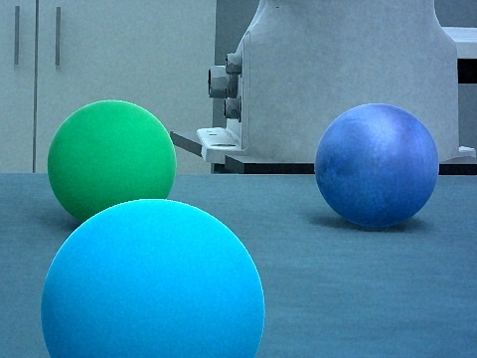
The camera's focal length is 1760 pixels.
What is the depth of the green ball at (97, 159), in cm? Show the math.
Physical size ≈ 6.2 cm
Opposite edges: (47, 174), (170, 139)
Apparent size = √((170 - 47)² + (174 - 139)²) = 128 px
Distance from the camera = focal length · physical size / apparent size = 1760 · 6.2 / 128 = 85.2 cm
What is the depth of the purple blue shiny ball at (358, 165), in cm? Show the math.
Physical size ≈ 6.2 cm
Opposite edges: (314, 165), (438, 165)
Apparent size = 438 - 314 = 124 px
Distance from the camera = focal length · physical size / apparent size = 1760 · 6.2 / 124 = 88.0 cm
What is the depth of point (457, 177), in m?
1.109
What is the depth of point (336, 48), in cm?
111.0
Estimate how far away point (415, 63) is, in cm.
112.4
